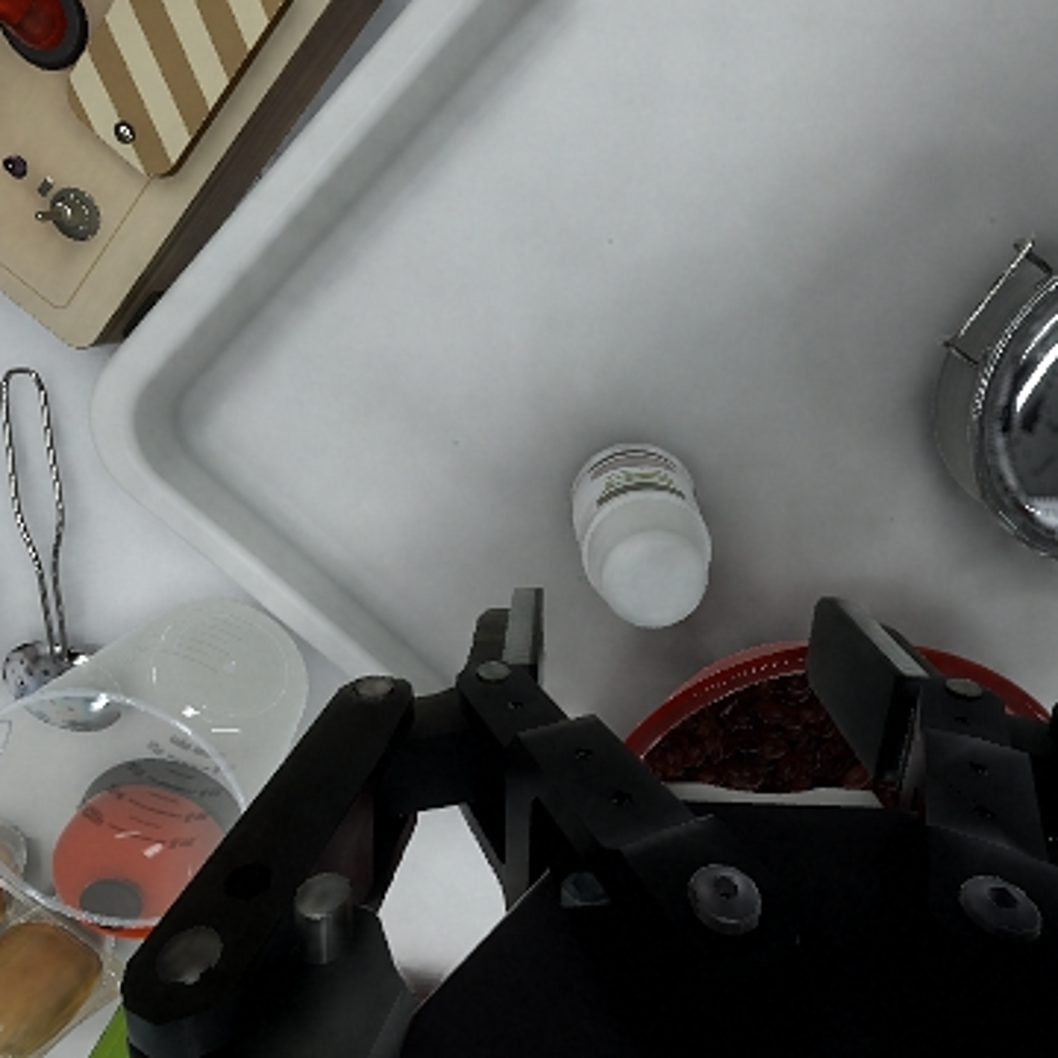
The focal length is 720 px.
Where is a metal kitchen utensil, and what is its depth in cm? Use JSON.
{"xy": [24, 650], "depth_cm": 27.5}
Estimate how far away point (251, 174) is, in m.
0.22
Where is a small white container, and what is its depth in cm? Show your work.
Position in the image: (639, 562)
Edges: (582, 554), (702, 514)
Apparent span = sqrt((702 - 582)**2 + (554 - 514)**2) = 126 px
True span ~ 3.6 cm
Depth = focal length * true span / apparent span = 720 * 3.6 / 126 = 20.6 cm
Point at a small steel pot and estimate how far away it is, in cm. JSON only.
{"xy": [1003, 307], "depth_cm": 21.3}
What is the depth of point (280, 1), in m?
0.19
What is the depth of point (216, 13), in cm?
18.7
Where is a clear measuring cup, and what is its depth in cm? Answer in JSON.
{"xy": [171, 715], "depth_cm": 19.6}
